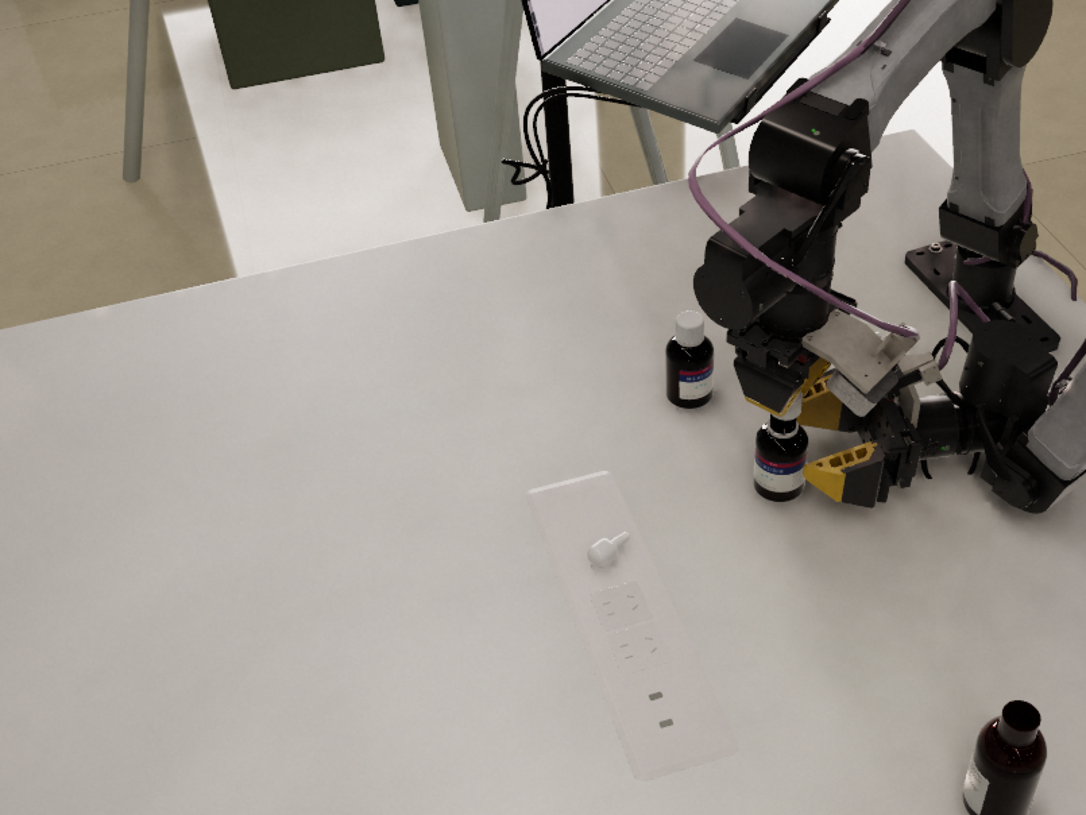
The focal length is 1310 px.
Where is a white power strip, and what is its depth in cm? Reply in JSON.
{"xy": [587, 525], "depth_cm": 120.2}
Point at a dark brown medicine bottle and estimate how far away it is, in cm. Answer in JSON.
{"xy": [784, 441], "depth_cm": 116.9}
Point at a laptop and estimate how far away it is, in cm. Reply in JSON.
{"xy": [712, 34], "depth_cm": 160.3}
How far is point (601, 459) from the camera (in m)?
1.26
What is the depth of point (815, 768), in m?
1.01
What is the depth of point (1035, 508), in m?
1.15
